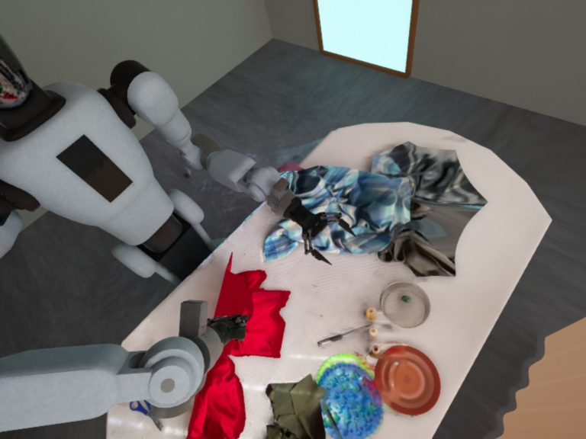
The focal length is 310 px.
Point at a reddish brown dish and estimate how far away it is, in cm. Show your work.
Position in the image: (405, 392)
Endpoints: (385, 402), (429, 358)
Apparent size = sqrt((429 - 385)^2 + (402 - 358)^2) = 62 px
True size ≈ 14.4 cm
Depth = focal length * true size / apparent size = 310 * 14.4 / 62 = 72.0 cm
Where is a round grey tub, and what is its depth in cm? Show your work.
Position in the image: (410, 319)
Endpoints: (405, 281), (405, 328)
Apparent size = 328 - 281 = 47 px
True size ≈ 11.9 cm
Depth = focal length * true size / apparent size = 310 * 11.9 / 47 = 78.5 cm
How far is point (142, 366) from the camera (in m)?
0.444
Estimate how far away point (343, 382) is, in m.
0.761
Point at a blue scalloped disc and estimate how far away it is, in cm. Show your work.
Position in the image: (361, 417)
Endpoints: (321, 407), (372, 398)
Apparent size = sqrt((372 - 321)^2 + (407 - 398)^2) = 52 px
True size ≈ 12.2 cm
Depth = focal length * true size / apparent size = 310 * 12.2 / 52 = 72.7 cm
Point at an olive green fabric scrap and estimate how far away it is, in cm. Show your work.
Position in the image: (293, 414)
Endpoints: (271, 406), (321, 406)
Apparent size = 321 - 271 = 50 px
True size ≈ 12.4 cm
Depth = focal length * true size / apparent size = 310 * 12.4 / 50 = 76.9 cm
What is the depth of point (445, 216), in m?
0.894
